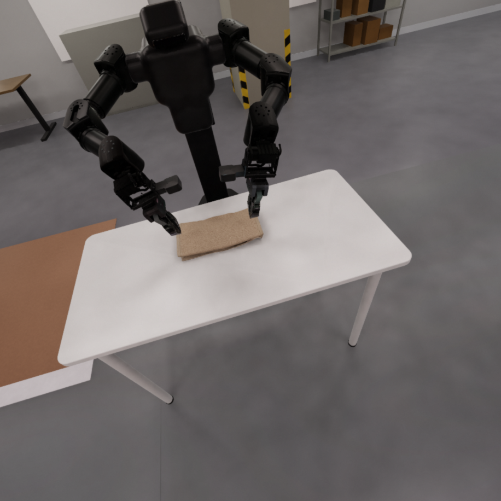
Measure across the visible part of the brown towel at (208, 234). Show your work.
True span ≈ 33.4 cm
Opposite edges: (176, 243), (259, 222)
Span in the image = √((259 − 176)² + (243 − 222)²) = 86 px
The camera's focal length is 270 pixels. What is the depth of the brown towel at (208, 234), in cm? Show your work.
Depth = focal length × true span / span in the image = 270 × 33.4 / 86 = 104.9 cm
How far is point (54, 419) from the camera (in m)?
1.475
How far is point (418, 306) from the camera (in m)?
1.589
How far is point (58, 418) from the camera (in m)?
1.475
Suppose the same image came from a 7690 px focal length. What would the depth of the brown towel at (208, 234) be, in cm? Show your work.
Depth = focal length × true span / span in the image = 7690 × 33.4 / 86 = 2986.6 cm
